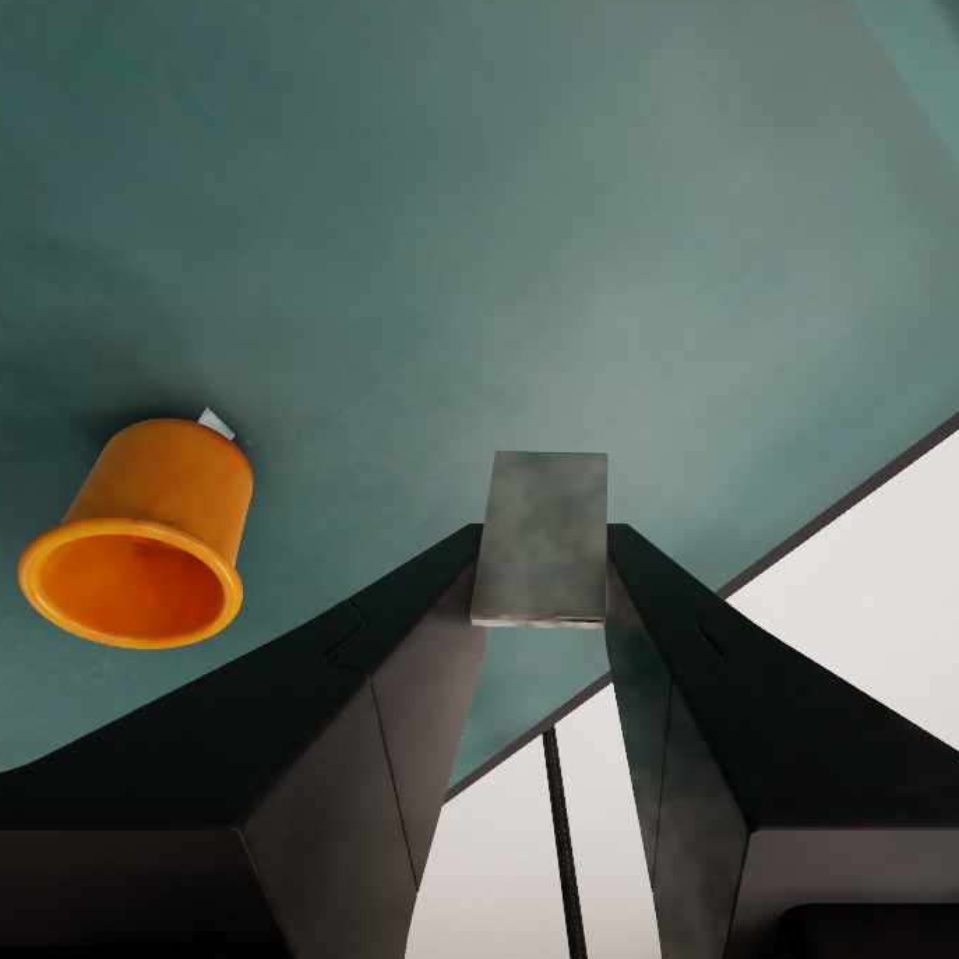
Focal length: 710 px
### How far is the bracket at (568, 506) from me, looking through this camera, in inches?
4.3 inches

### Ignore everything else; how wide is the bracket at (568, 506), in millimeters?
19 millimeters

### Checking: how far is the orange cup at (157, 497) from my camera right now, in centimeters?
21.6 centimeters

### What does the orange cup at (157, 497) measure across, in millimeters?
60 millimeters

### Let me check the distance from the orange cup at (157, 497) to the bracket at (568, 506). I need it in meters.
0.166 meters

